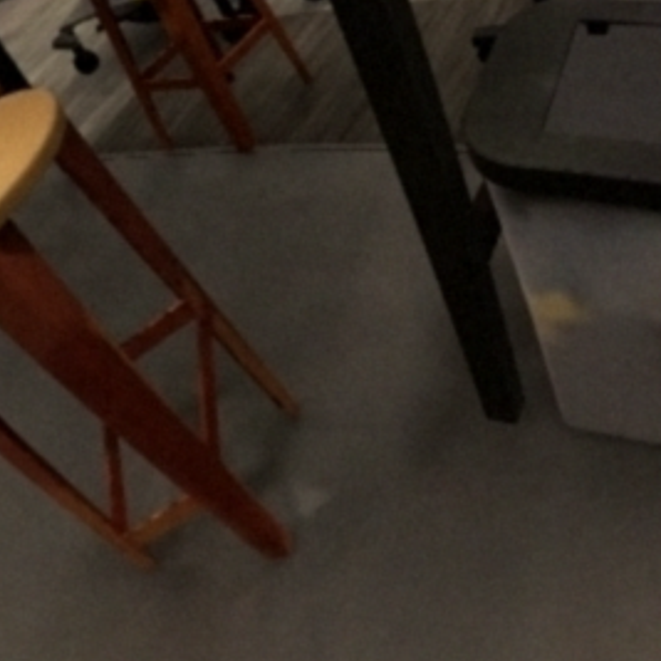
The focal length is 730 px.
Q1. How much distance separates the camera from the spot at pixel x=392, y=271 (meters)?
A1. Approximately 1.35 m

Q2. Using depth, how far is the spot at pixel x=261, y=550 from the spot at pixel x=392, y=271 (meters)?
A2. Approximately 0.57 m

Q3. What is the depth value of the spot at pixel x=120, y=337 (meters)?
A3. Approximately 1.53 m

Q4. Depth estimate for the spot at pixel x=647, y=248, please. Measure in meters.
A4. Approximately 0.62 m

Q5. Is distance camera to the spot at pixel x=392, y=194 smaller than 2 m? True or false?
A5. True

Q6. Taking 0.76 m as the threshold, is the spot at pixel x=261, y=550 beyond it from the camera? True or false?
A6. True

